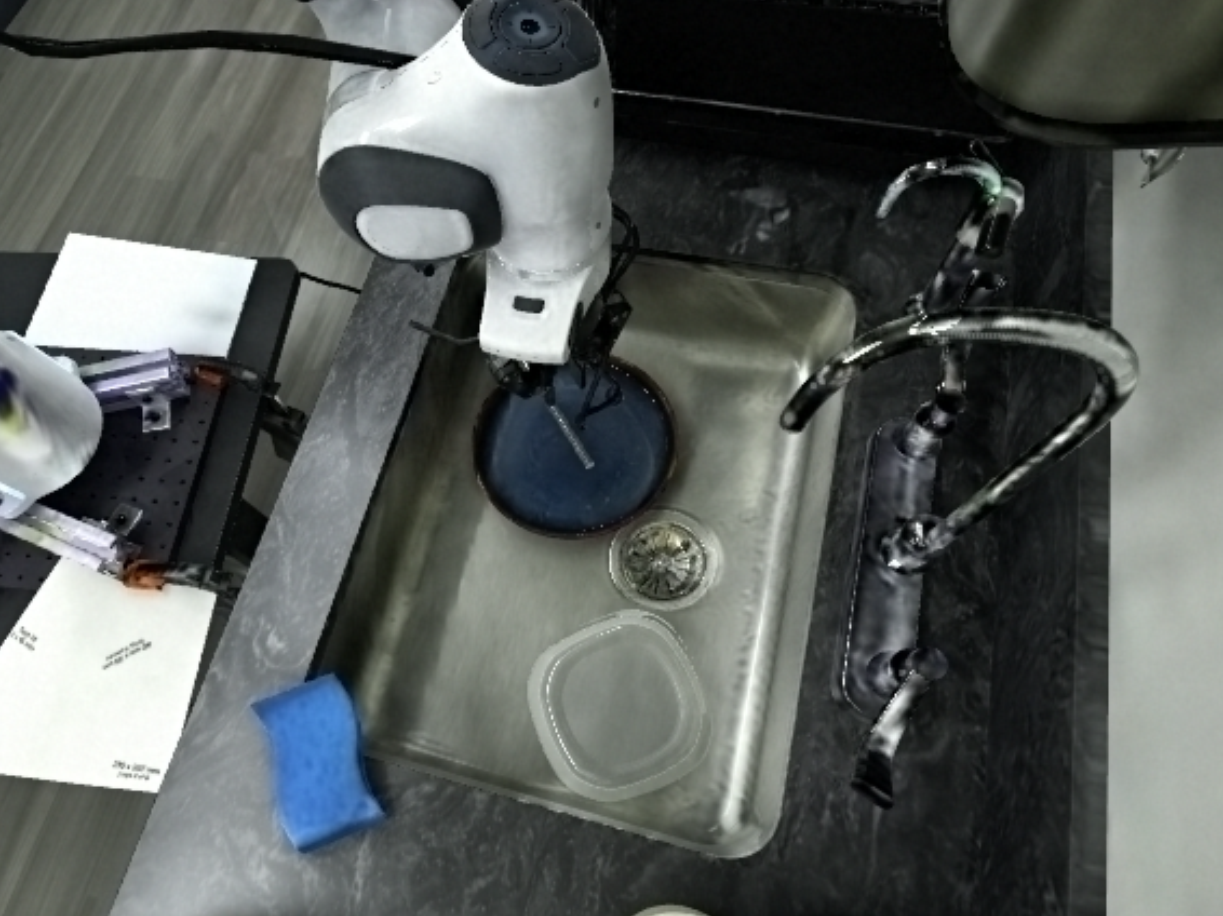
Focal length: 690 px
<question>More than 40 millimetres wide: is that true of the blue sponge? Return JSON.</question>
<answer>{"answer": true}</answer>
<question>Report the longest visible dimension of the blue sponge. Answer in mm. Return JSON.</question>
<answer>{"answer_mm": 119}</answer>
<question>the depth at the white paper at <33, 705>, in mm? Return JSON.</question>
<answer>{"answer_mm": 695}</answer>
